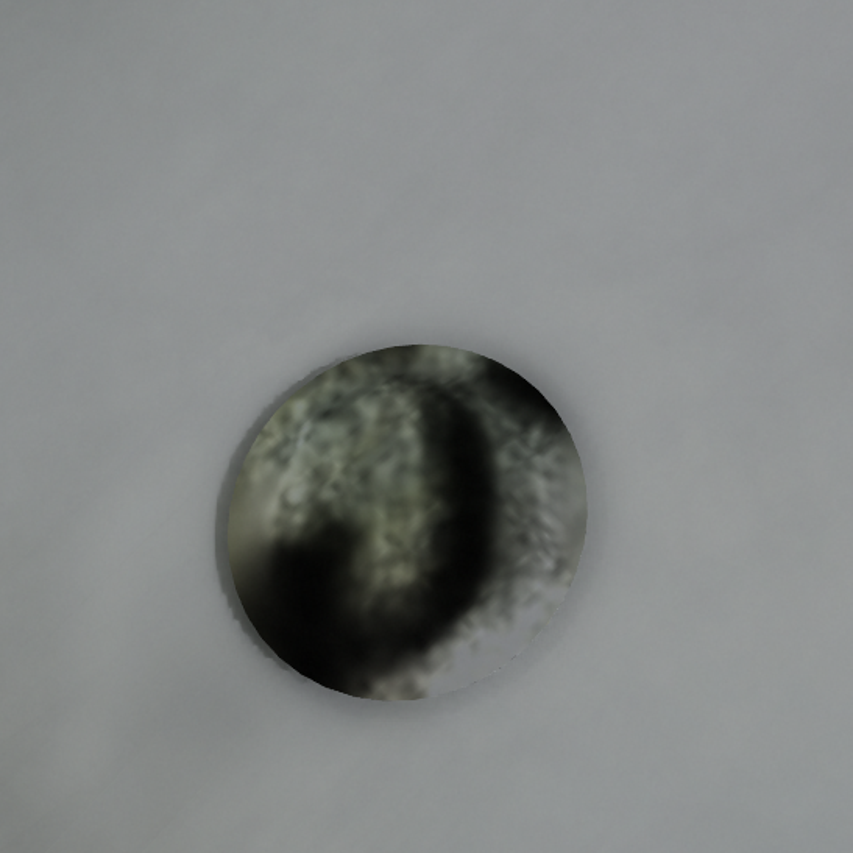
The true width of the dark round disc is 6cm.
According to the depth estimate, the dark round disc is 15cm from the camera.
